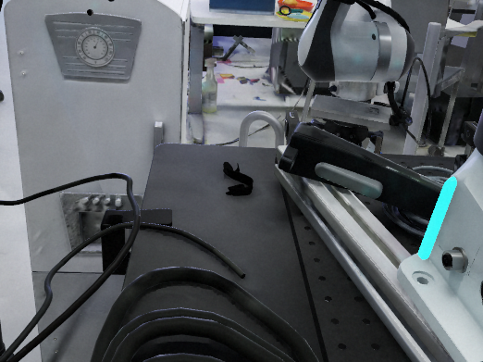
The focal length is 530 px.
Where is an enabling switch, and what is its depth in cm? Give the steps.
Location: (408, 187)
Endpoints: (354, 192), (370, 150)
Span in pixels = √((370 − 354)² + (192 − 150)²) = 45 px
True span ≈ 4.3 cm
Distance from the camera = focal length × true span / span in pixels = 530 × 4.3 / 45 = 50.6 cm
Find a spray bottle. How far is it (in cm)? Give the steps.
Location: (210, 101)
Endpoints: (209, 57), (209, 112)
Span in pixels = 112 − 57 = 55 px
True span ≈ 28.3 cm
Distance from the camera = focal length × true span / span in pixels = 530 × 28.3 / 55 = 272.7 cm
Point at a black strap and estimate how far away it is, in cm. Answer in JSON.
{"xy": [229, 171], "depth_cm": 62.2}
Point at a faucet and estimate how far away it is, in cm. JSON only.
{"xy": [248, 118], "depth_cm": 108.7}
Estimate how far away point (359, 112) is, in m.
0.889
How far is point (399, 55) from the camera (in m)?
0.812
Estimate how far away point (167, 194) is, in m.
0.582
